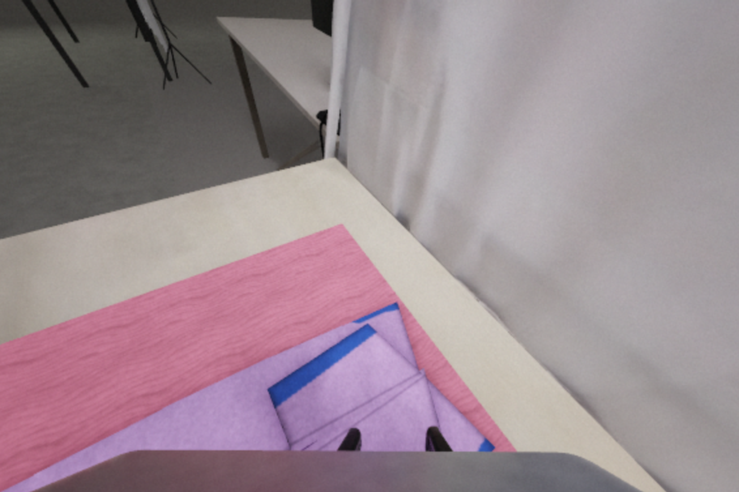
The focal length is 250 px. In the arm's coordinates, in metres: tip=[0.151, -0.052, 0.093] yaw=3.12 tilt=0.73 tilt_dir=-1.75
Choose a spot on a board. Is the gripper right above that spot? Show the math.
Board: pixel (67, 376)
Going straight down, the gripper lands at: (379, 448)
Offset right in the picture ≈ -0.264 m
Offset up in the picture ≈ 0.049 m
Picture right, in the arm's axes = (cos(yaw), sin(yaw)) = (cos(3.12), sin(3.12)) = (-1.000, 0.022)
Picture up, in the arm's axes = (-sin(yaw), cos(yaw)) = (-0.022, -1.000)
Move = offset right × picture right + offset up × picture up = -0.264 × (-1.000, 0.022) + 0.049 × (-0.022, -1.000) = (0.263, -0.055) m
Goal = tip + move = (0.151, -0.052) + (0.263, -0.055) = (0.414, -0.107) m
Distance to move = √(0.263² + (-0.055)²) = 0.269 m
Lined up (within 0.02 m)? 0.269 ≥ 0.02, so no
